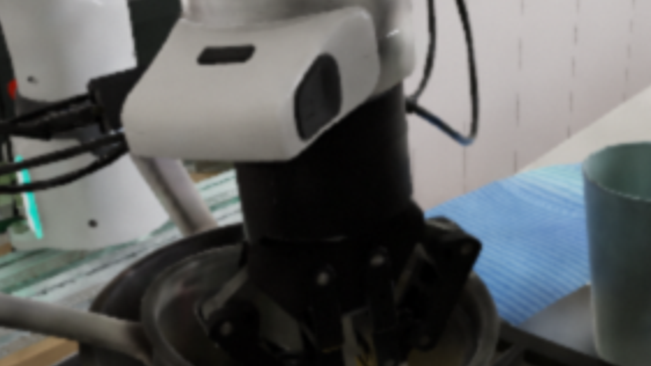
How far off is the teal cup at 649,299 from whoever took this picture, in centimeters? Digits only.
55.4
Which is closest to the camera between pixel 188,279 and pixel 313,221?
pixel 313,221
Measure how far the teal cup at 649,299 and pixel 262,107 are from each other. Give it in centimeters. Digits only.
35.8
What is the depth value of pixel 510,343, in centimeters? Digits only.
56.4
